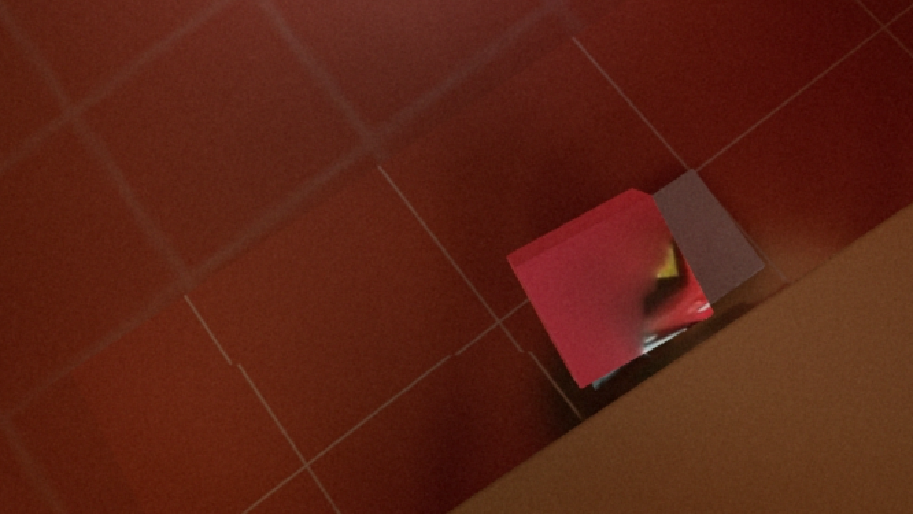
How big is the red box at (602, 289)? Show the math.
Physical size ≈ 17.5 cm
Endpoints: (541, 323), (678, 248)
Size in the image = sqrt((678 - 541)^2 + (323 - 248)^2) = 156 px
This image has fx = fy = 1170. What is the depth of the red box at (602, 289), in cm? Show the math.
Depth = focal length * physical size / size in the image = 1170 * 17.5 / 156 = 131.2 cm
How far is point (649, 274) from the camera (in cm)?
131.9
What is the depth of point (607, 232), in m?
1.310
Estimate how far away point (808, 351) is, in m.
0.661
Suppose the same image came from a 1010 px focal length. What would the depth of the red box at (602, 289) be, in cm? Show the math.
Depth = focal length * physical size / size in the image = 1010 * 17.5 / 156 = 113.3 cm
